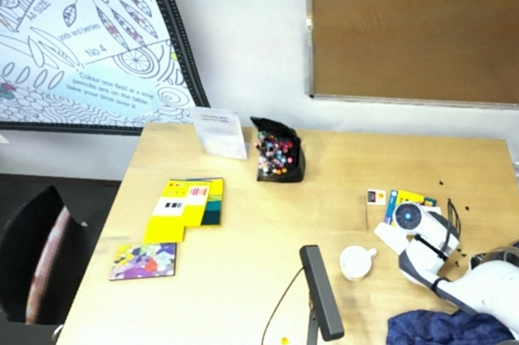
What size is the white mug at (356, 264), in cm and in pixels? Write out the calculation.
Physical size ≈ 10.7 cm
Endpoints: (355, 280), (359, 246)
Size in the image = √((359 − 355)² + (280 − 246)²) = 34 px
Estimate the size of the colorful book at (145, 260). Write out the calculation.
Physical size ≈ 20.4 cm
Endpoints: (113, 263), (175, 258)
Size in the image = √((175 − 113)² + (263 − 258)²) = 62 px
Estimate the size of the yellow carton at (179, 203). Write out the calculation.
Physical size ≈ 23.5 cm
Endpoints: (168, 242), (186, 180)
Size in the image = √((186 − 168)² + (242 − 180)²) = 65 px
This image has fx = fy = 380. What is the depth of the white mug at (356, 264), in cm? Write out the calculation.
Distance = focal length × physical size / size in the image = 380 × 10.7 / 34 = 119.6 cm
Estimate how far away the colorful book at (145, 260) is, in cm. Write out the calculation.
Distance = focal length × physical size / size in the image = 380 × 20.4 / 62 = 125.0 cm
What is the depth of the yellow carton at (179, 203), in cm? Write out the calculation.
Distance = focal length × physical size / size in the image = 380 × 23.5 / 65 = 137.4 cm
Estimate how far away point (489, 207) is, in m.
1.395
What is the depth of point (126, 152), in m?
1.957
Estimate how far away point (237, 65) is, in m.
1.392
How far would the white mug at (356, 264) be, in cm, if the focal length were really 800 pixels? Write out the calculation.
Distance = focal length × physical size / size in the image = 800 × 10.7 / 34 = 251.8 cm
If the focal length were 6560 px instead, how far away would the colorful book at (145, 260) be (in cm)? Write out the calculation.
Distance = focal length × physical size / size in the image = 6560 × 20.4 / 62 = 2158.5 cm
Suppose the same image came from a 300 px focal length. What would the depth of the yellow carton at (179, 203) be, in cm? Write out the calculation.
Distance = focal length × physical size / size in the image = 300 × 23.5 / 65 = 108.5 cm
